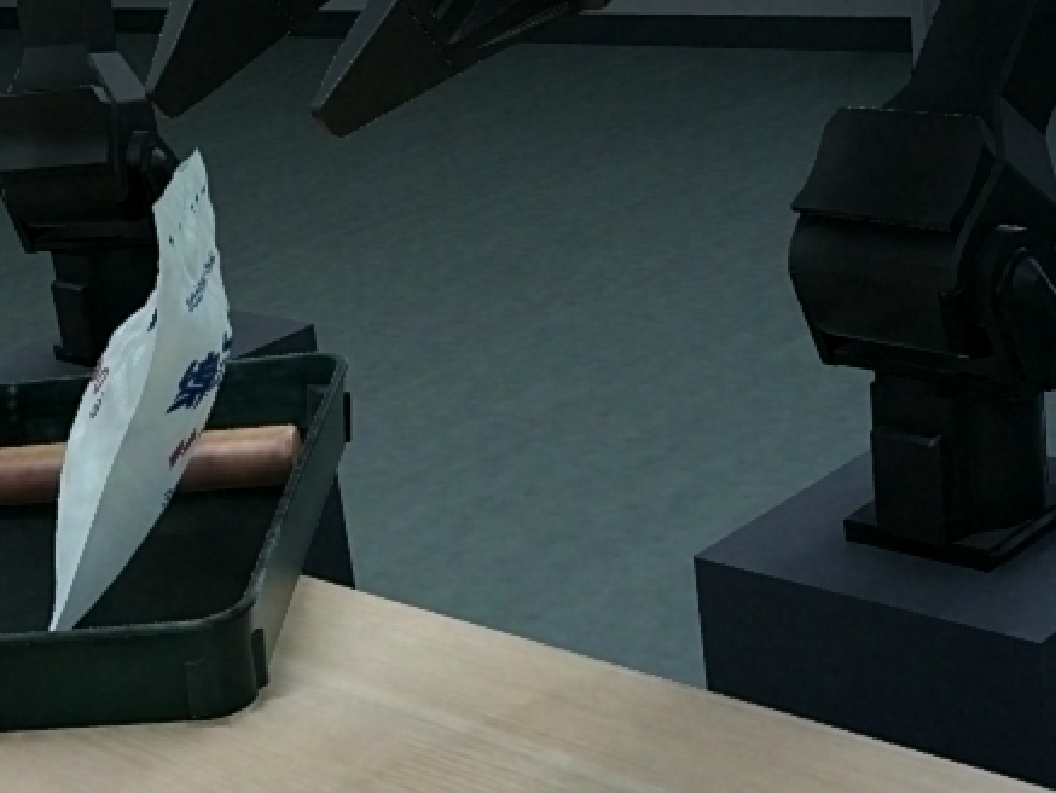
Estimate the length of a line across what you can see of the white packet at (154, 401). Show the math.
Real size ≈ 4.6 cm
Opposite edges: (92, 378), (206, 420)
Size in the image = √((206 - 92)² + (420 - 378)²) = 121 px
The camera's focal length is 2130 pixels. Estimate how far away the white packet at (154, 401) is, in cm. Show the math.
Depth = focal length × real size / size in the image = 2130 × 4.6 / 121 = 81.0 cm
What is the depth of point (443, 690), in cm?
72.6
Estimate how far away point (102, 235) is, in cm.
111.9
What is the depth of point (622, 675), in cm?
71.5
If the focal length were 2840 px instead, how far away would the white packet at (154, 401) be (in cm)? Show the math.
Depth = focal length × real size / size in the image = 2840 × 4.6 / 121 = 108.0 cm
